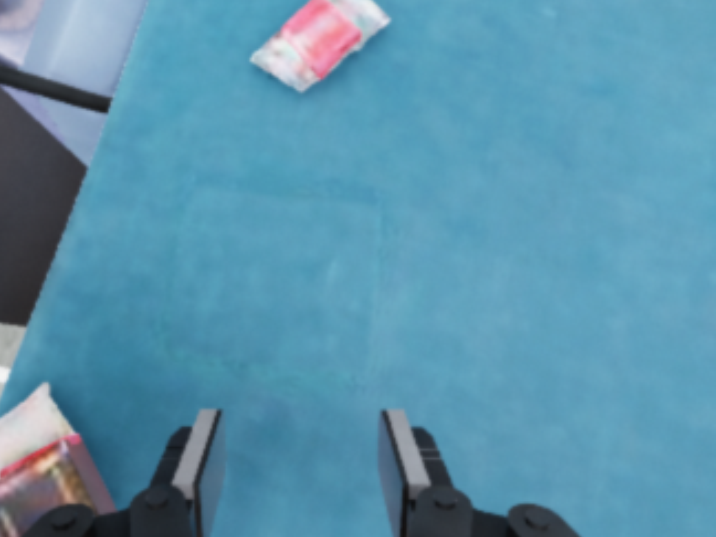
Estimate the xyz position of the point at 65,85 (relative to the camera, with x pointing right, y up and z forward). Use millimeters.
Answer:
(-264, 165, 470)

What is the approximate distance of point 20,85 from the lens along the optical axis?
0.452m

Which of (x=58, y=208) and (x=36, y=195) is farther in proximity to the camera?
(x=58, y=208)

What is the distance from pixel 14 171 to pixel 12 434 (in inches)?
7.21

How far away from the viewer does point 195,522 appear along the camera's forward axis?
0.424 feet

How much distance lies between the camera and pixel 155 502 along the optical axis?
4.57 inches

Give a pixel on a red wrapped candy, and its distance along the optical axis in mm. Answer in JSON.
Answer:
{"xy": [323, 36], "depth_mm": 303}

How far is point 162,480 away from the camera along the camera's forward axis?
0.133 meters

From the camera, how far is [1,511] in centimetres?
23.4

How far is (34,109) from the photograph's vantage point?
1.780 feet

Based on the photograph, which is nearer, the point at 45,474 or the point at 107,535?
the point at 107,535

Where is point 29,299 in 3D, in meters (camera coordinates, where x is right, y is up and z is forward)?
(-0.264, -0.025, 0.418)

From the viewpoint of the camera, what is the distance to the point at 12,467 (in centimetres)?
24.3

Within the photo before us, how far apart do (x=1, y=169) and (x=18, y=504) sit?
0.687 feet

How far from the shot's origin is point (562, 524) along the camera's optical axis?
0.120m

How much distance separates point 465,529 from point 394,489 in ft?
0.093

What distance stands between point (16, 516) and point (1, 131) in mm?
224

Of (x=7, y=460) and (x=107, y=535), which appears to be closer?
(x=107, y=535)
